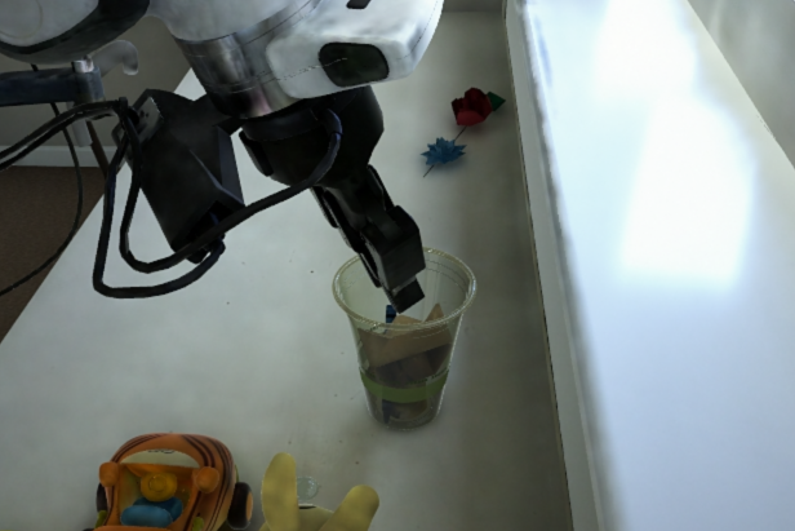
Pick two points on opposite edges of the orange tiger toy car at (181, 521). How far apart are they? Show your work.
True size ≈ 9.4 cm
Endpoints: (97, 521), (250, 521)
Size in the image = 250 - 97 = 153 px
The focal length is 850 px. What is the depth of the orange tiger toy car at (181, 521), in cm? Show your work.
Distance from the camera = focal length × true size / size in the image = 850 × 9.4 / 153 = 52.2 cm
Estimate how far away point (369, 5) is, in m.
0.400
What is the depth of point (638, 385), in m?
0.224
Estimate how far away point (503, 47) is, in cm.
124.1
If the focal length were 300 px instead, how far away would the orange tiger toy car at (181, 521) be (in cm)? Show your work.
Distance from the camera = focal length × true size / size in the image = 300 × 9.4 / 153 = 18.4 cm
